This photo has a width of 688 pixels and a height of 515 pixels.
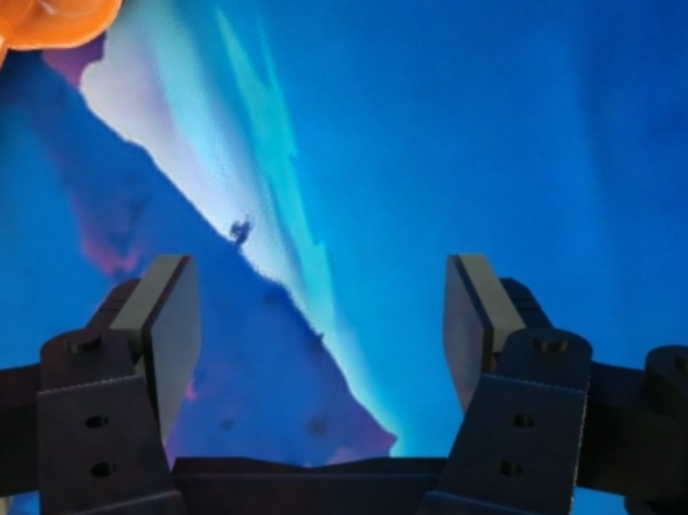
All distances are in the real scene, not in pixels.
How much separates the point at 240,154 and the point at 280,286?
0.076 meters

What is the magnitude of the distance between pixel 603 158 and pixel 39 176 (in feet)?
0.962

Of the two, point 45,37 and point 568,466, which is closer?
point 568,466

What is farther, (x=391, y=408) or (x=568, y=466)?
(x=391, y=408)

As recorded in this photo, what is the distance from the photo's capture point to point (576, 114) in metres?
0.393

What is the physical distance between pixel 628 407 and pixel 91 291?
1.193 feet

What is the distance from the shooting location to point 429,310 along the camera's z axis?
429 mm

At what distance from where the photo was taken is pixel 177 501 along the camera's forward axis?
66 mm

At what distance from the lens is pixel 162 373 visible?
0.409 ft

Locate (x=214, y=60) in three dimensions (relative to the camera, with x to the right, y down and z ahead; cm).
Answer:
(-6.4, -9.7, 38.1)

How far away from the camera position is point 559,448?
7.8cm

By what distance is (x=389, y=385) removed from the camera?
0.445 metres

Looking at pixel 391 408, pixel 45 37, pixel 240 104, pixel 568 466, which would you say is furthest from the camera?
pixel 391 408

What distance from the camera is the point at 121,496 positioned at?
0.230 feet

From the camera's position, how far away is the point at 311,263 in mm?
418

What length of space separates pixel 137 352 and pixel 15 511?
1.366 feet

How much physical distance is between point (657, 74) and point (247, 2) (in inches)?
8.11

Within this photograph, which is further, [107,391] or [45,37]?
[45,37]

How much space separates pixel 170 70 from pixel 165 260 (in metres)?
0.260

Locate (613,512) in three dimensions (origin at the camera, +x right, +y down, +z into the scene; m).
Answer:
(0.167, 0.158, 0.478)

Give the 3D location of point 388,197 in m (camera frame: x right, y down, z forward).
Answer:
(0.023, -0.031, 0.407)

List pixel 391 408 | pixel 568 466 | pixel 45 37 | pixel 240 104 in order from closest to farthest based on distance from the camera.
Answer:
pixel 568 466, pixel 45 37, pixel 240 104, pixel 391 408

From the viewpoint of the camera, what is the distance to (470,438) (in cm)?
7.9
